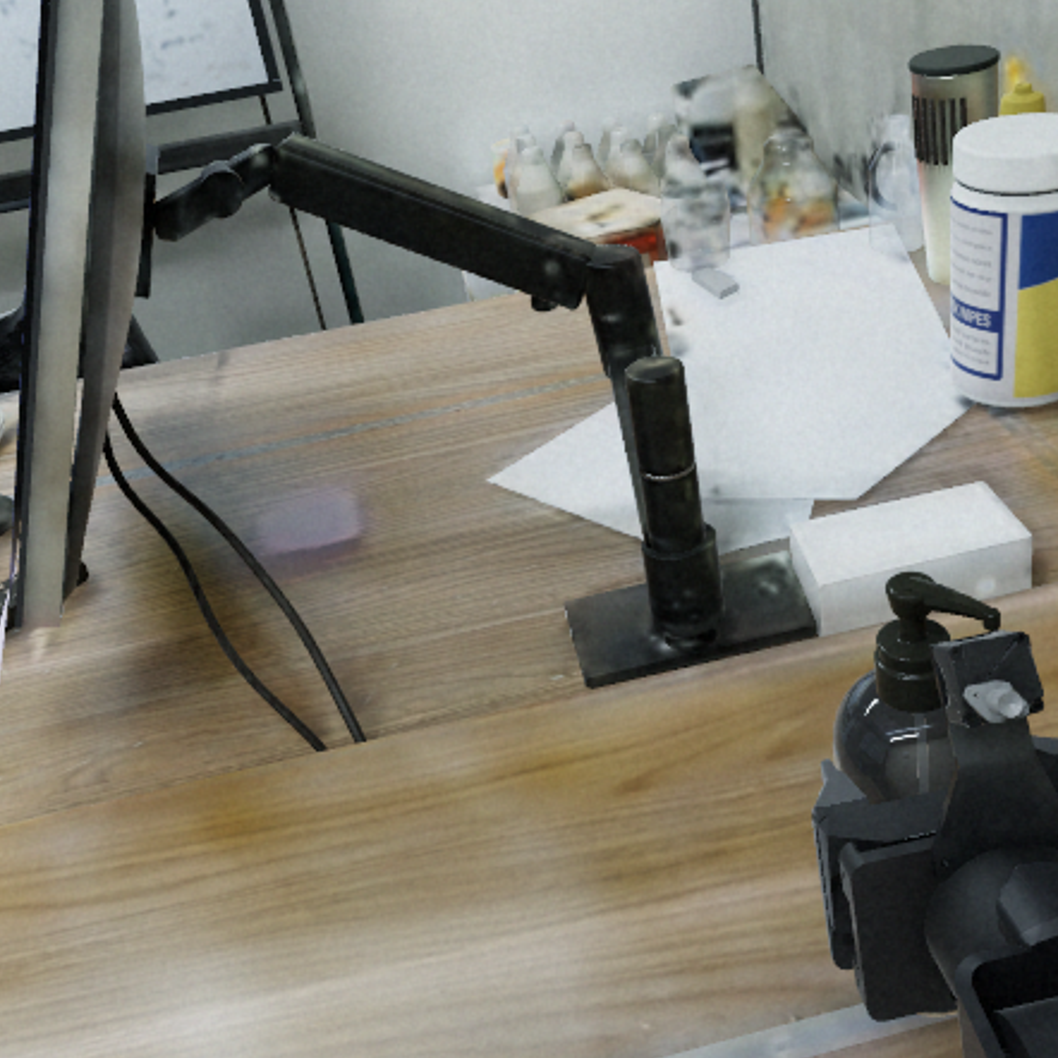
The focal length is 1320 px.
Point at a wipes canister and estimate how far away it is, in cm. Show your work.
Position in the image: (1030, 319)
Edge pixels: (1025, 114), (1025, 406)
Size in the image = 406 − 114 = 292 px
Physical size ≈ 22.7 cm
Distance = focal length × physical size ÷ size in the image = 1320 × 22.7 ÷ 292 = 102.6 cm
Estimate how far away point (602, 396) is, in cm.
120.5
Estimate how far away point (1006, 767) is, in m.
0.420
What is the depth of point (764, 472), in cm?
103.2
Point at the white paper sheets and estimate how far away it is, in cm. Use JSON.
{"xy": [824, 403], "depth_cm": 111.9}
